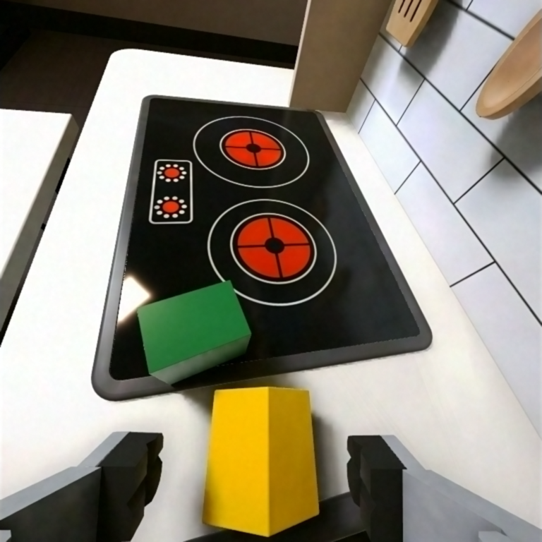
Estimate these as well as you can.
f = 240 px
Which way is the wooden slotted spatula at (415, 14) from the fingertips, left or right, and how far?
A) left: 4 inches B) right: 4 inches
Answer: B
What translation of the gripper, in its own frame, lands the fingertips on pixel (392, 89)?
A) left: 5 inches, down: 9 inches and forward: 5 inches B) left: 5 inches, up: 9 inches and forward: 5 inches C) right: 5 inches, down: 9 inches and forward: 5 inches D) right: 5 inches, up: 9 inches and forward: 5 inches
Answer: D
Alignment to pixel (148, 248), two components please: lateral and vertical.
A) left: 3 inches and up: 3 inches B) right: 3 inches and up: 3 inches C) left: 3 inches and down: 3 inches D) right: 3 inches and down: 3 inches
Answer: A
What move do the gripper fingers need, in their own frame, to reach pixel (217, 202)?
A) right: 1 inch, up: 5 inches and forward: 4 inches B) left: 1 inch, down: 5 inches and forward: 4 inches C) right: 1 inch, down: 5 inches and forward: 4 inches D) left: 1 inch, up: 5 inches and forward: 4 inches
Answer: D
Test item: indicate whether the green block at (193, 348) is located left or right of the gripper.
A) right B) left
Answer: B
